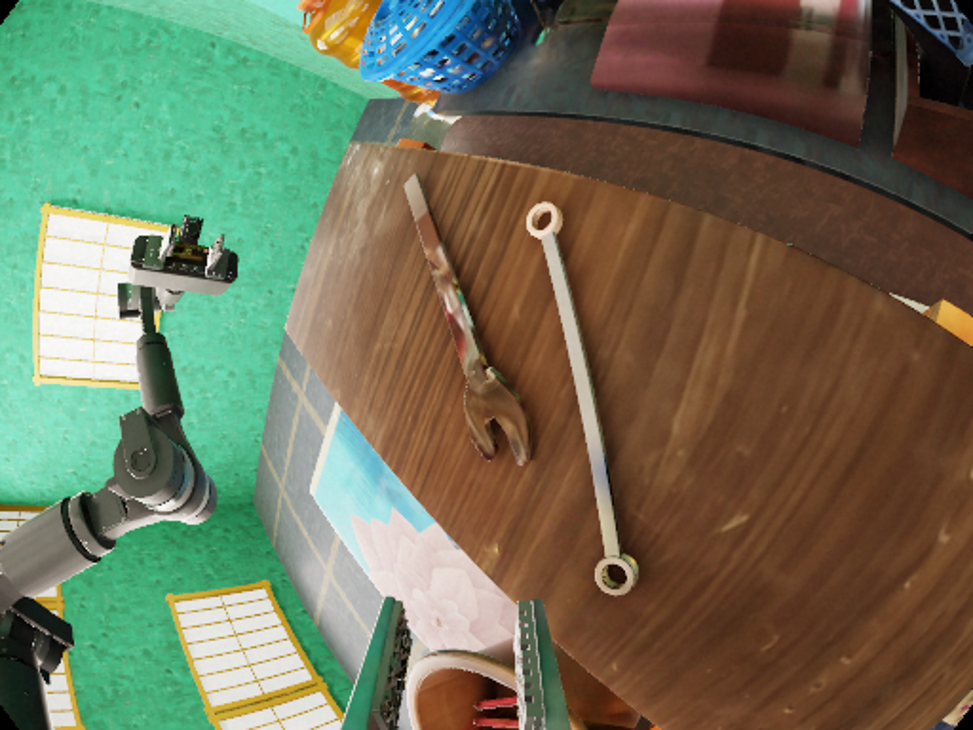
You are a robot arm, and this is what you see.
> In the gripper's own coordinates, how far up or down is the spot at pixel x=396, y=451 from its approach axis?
2.7 centimeters down
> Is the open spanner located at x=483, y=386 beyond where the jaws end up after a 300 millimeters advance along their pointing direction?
no
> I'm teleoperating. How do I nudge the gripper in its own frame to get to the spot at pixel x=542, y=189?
3.7 centimeters right; 13.7 centimeters up; 14.2 centimeters forward
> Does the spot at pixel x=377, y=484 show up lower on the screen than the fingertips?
no
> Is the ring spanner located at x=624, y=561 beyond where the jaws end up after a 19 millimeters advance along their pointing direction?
yes
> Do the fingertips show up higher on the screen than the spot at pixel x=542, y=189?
no
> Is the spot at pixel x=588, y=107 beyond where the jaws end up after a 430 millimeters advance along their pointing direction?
no
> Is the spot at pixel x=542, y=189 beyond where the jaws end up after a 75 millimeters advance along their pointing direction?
yes
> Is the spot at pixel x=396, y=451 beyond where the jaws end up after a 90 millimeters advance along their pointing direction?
yes
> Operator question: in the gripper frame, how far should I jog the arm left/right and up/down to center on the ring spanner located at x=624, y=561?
6.5 centimeters right; 1.7 centimeters down
